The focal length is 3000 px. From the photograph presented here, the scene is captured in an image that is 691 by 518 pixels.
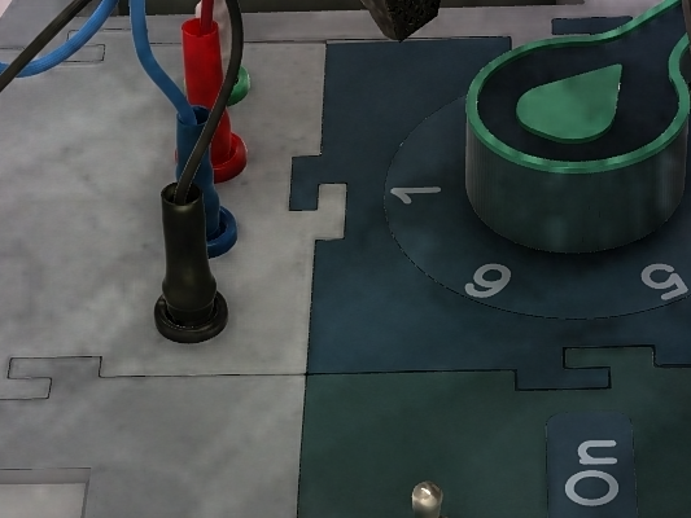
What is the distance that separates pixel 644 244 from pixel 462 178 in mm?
40

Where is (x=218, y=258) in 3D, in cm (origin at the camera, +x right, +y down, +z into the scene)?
(-2.4, 0.0, 56.2)

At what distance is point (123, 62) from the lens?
61.1 cm

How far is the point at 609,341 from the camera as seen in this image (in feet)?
1.768

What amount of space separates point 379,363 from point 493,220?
1.57 inches

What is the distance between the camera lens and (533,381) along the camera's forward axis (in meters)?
0.532

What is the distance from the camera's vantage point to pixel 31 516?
1.692ft

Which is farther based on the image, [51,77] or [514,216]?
[51,77]

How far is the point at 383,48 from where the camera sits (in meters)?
0.610

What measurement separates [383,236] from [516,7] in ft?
0.252

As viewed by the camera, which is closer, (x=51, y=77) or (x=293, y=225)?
(x=293, y=225)

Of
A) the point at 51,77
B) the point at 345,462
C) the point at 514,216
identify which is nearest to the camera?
the point at 345,462

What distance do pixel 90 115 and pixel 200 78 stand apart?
38 millimetres

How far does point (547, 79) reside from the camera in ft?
1.856

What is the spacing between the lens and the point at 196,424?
1.734 feet

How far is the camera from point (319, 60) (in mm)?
608

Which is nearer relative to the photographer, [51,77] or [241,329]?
[241,329]

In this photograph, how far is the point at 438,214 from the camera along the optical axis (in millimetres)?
569

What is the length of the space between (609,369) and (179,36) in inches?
5.25

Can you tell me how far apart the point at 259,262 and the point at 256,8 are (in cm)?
10.4

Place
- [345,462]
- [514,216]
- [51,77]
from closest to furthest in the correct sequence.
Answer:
[345,462] → [514,216] → [51,77]

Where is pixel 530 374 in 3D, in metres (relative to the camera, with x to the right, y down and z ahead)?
(0.033, 0.021, 0.533)

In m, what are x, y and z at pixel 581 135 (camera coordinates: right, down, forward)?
(0.043, -0.023, 0.550)
